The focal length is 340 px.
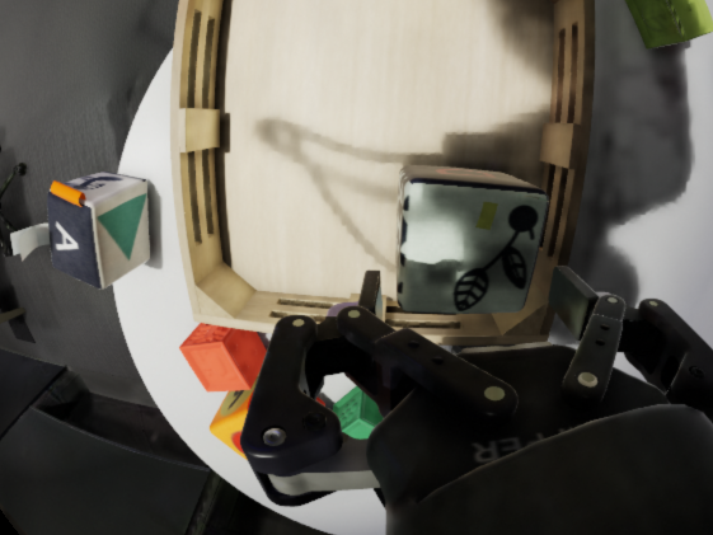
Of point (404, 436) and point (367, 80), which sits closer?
point (404, 436)

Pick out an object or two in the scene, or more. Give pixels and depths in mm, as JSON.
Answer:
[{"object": "lime green block", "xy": [661, 5], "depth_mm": 119}, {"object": "patterned cube", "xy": [478, 233], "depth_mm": 169}]

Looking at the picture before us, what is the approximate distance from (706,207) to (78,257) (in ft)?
1.980

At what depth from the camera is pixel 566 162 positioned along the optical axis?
0.585ft

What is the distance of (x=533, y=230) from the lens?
16.4 cm

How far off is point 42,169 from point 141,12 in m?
0.928

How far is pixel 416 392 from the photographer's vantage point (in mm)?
83

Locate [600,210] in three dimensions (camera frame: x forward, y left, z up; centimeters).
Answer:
(23.2, -20.9, 4.5)

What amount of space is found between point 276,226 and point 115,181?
0.537 feet

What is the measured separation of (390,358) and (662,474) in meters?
0.073

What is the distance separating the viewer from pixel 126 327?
0.350 meters

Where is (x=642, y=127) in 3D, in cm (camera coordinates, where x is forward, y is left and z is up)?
(19.6, -24.5, 11.6)

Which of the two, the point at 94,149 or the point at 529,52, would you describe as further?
the point at 94,149

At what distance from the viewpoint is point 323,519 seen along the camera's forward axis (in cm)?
48.7

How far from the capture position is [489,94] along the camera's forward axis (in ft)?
0.675

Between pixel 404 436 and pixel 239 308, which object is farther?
pixel 239 308

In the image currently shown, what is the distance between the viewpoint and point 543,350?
3.53 inches

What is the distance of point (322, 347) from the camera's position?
4.35 inches
